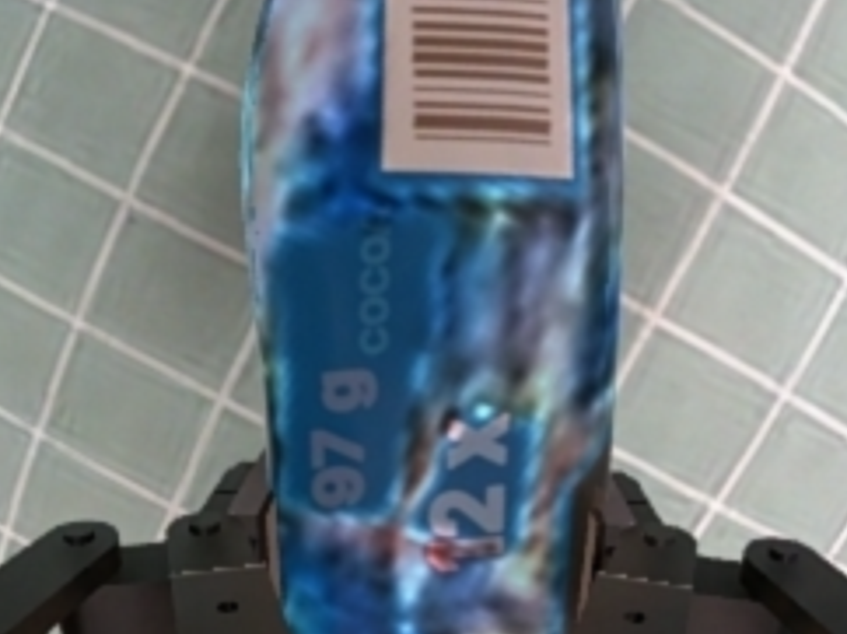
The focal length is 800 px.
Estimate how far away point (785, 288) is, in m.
0.211
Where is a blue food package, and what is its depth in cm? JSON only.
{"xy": [439, 19], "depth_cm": 10.5}
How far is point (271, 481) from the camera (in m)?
0.129
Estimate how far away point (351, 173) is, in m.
0.110
